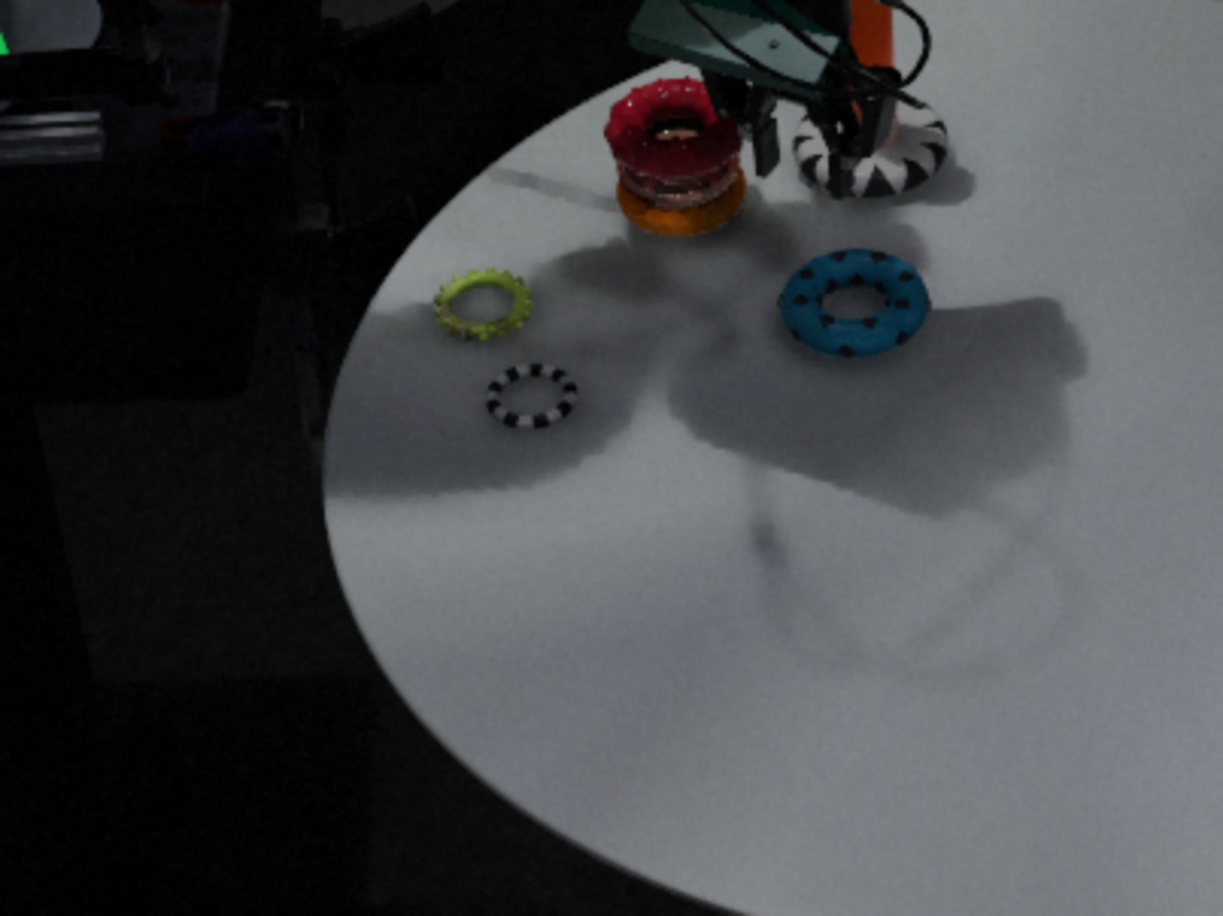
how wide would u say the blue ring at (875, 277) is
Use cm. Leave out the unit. 10
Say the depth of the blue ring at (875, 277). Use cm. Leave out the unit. 284
